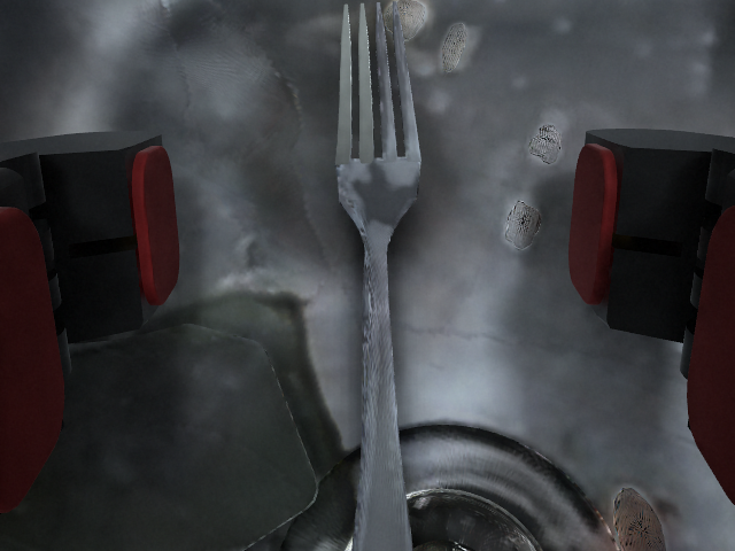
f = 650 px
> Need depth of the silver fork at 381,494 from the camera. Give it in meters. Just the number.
0.171
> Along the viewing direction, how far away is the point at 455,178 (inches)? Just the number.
8.2
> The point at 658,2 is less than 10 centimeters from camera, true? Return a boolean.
false
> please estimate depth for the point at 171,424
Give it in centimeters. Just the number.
17.9
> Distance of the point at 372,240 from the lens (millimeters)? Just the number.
192
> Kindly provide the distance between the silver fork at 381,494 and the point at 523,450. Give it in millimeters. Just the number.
42
